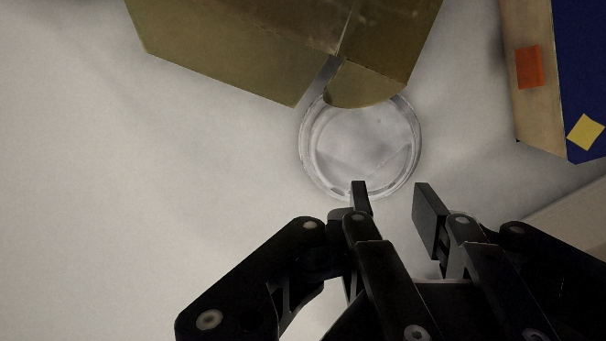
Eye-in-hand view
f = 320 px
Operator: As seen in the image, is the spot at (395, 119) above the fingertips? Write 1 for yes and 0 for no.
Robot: 1.
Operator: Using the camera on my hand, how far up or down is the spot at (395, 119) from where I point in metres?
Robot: 0.031 meters up.
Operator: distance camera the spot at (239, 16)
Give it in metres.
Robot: ~0.153 meters.
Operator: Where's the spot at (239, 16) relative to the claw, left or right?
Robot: Left.
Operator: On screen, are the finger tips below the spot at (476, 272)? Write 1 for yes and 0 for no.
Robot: 0.
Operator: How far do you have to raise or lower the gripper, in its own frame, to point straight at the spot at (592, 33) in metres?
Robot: 0.084 meters up.
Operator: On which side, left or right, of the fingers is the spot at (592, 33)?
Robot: Right.
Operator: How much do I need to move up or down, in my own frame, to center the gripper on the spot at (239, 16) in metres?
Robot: 0.091 meters up.
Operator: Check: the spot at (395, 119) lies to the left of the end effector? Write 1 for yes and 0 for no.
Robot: 0
